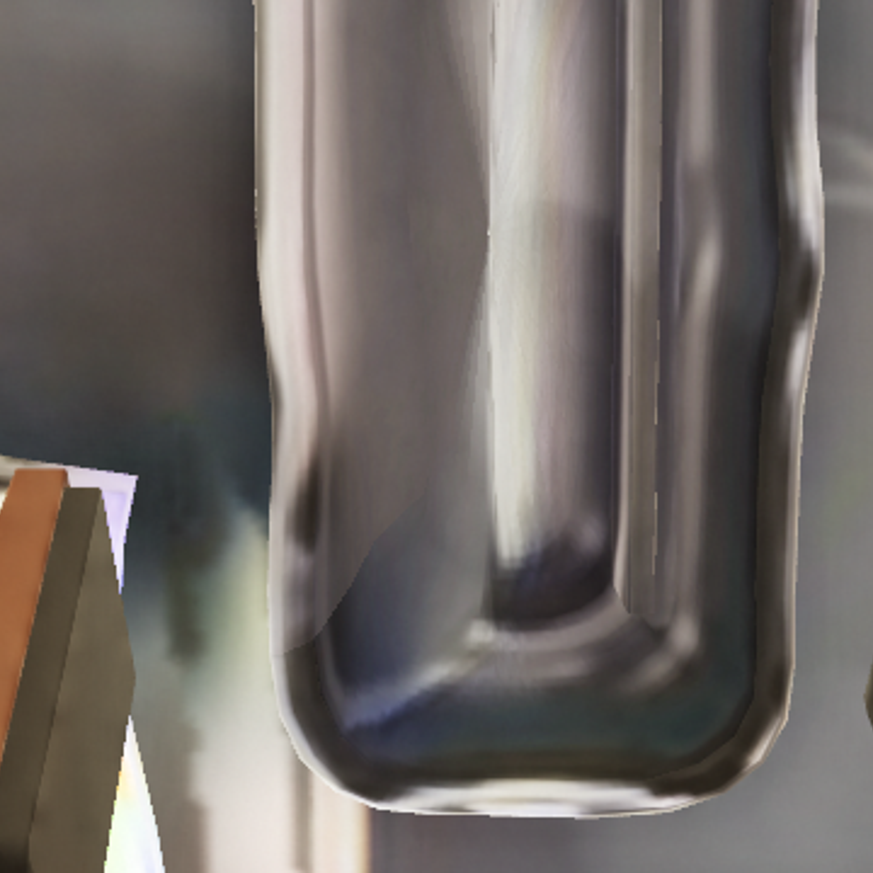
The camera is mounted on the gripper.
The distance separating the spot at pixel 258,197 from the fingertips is 4 centimeters.
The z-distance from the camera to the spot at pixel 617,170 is 17 centimeters.
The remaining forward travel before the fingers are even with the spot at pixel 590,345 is 4 centimeters.
